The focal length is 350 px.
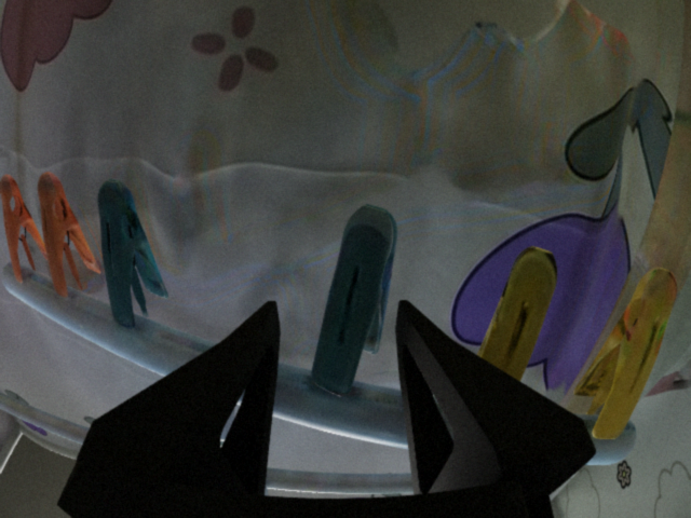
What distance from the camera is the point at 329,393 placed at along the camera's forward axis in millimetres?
118

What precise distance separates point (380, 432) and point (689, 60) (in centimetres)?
20.2

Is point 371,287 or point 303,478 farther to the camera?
point 303,478

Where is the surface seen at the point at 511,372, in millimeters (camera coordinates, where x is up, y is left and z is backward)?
(-35, -51, -96)

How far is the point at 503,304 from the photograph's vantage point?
0.10 meters

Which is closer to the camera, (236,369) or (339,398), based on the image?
(236,369)

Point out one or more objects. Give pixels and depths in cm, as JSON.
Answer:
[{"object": "clothes hanger", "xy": [114, 199], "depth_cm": 11.1}]

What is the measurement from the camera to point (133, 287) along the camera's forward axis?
139mm

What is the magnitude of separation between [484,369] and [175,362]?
0.382 ft

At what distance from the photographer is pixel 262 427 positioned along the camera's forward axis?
9.2 centimetres

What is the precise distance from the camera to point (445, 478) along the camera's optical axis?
6.3 centimetres

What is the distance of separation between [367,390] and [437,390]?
0.05 m

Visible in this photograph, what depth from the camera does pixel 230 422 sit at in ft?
0.48

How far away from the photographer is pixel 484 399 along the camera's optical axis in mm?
56

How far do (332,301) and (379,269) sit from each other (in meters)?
0.02

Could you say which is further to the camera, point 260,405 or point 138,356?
point 138,356

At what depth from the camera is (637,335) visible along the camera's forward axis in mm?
87

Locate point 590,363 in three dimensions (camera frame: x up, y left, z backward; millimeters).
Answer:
(-56, -133, -152)
